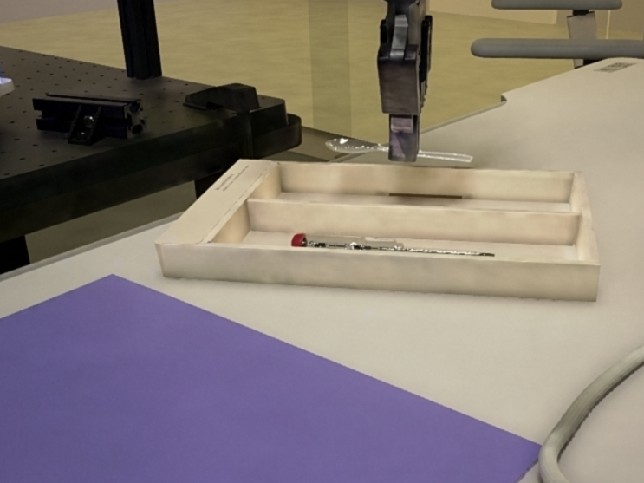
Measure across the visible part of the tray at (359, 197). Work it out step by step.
True size ≈ 28.9 cm
Edges: (182, 214), (595, 236)
Size in pixels = √((595 − 182)² + (236 − 214)²) = 414 px
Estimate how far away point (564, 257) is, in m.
0.588
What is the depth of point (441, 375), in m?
0.452
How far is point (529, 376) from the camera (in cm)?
45.0
